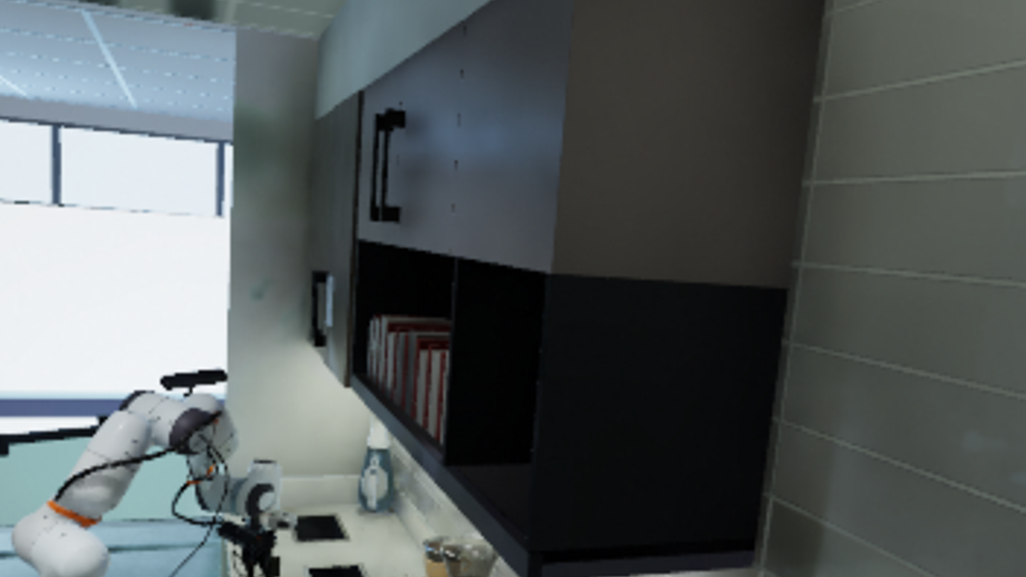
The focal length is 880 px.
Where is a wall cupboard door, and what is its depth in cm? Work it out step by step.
Location: (348, 161)
Opposite edges: (331, 372), (343, 102)
Size in pixels = √((343 - 331)² + (372 - 102)²) = 270 px
Physical size ≈ 75.6 cm
Depth = focal length · physical size / size in pixels = 880 · 75.6 / 270 = 246.4 cm
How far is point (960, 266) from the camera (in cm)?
89.1
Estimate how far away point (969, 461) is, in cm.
87.6
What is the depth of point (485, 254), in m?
1.26
